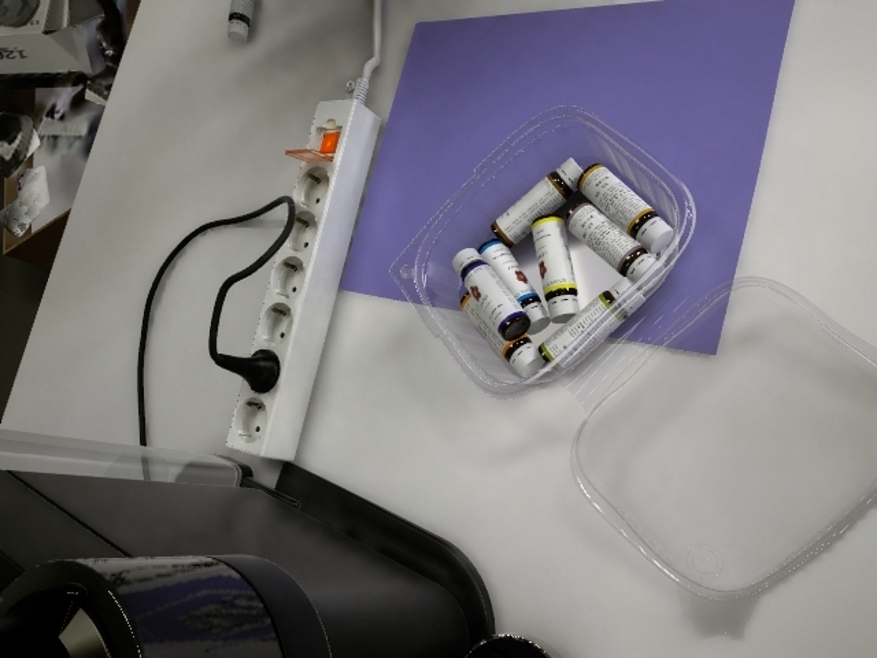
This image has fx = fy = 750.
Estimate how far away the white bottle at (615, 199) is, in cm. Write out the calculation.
Physical span ≈ 2.3 cm
Edge pixels: (604, 212), (627, 186)
Span in pixels = √((627 − 604)² + (212 − 186)²) = 35 px
Depth = focal length × physical span / span in pixels = 750 × 2.3 / 35 = 49.3 cm
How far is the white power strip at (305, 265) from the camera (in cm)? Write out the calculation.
Physical span ≈ 5.9 cm
Edge pixels: (275, 258), (341, 275)
Span in pixels = √((341 − 275)² + (275 − 258)²) = 68 px
Depth = focal length × physical span / span in pixels = 750 × 5.9 / 68 = 65.1 cm
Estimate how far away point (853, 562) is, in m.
0.416
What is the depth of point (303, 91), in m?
0.757
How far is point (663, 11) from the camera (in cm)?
55.8
